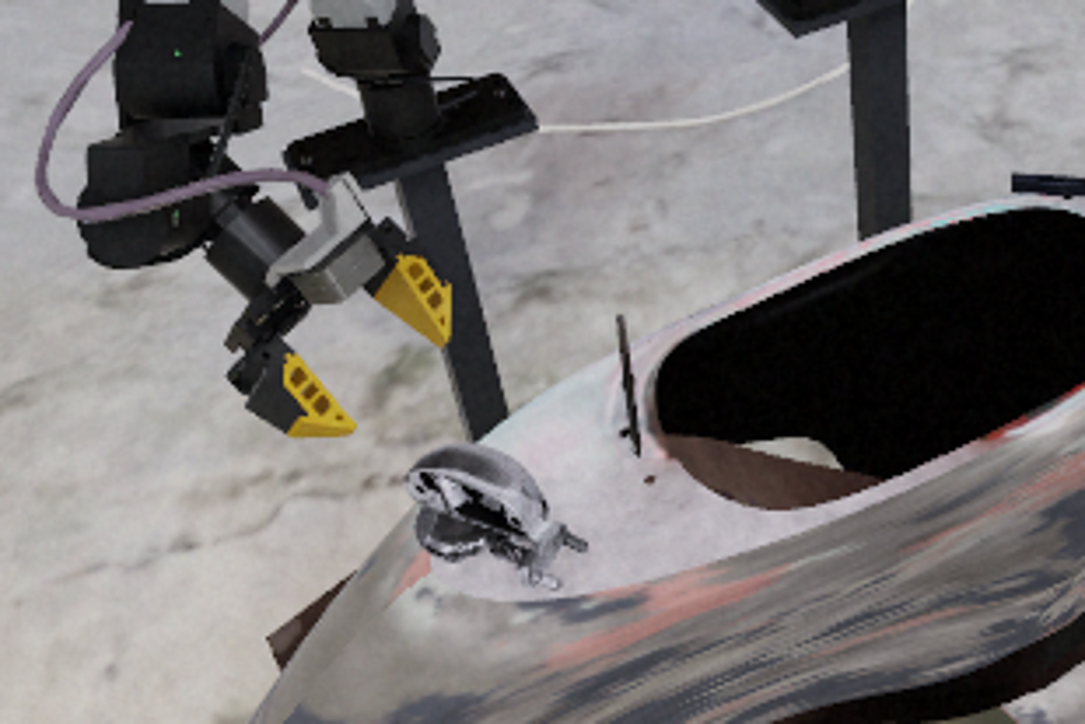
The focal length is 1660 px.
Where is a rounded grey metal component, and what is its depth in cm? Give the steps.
Location: (463, 487)
Endpoints: (403, 483), (587, 542)
Size in the image = √((587 − 403)² + (542 − 483)²) = 193 px
True size ≈ 13.0 cm
Depth = focal length × true size ÷ size in the image = 1660 × 13.0 ÷ 193 = 111.8 cm
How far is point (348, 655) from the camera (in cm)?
106.1
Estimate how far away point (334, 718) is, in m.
1.05
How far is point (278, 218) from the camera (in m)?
1.04
